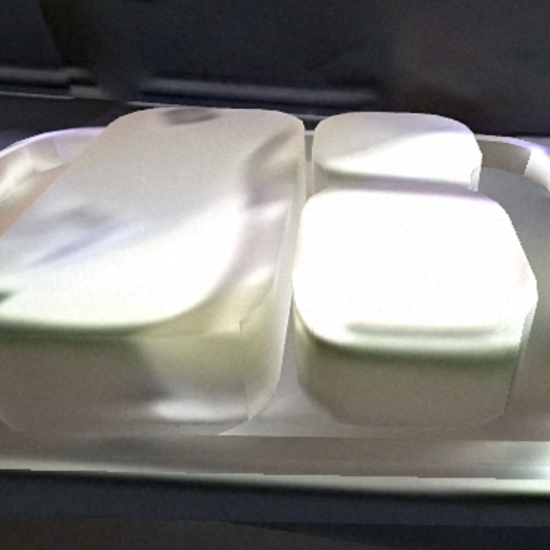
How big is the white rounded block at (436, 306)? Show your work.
Actual span ≈ 5.6 cm
Opposite edges: (292, 306), (536, 306)
Apparent span = 536 − 292 = 244 px
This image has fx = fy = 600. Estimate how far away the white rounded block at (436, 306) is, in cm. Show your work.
Depth = focal length × actual span / apparent span = 600 × 5.6 / 244 = 13.8 cm
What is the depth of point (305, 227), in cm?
16.6
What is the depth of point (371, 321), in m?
0.132
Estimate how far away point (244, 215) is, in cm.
17.1
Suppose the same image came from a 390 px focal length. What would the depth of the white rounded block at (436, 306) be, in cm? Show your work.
Depth = focal length × actual span / apparent span = 390 × 5.6 / 244 = 9.0 cm
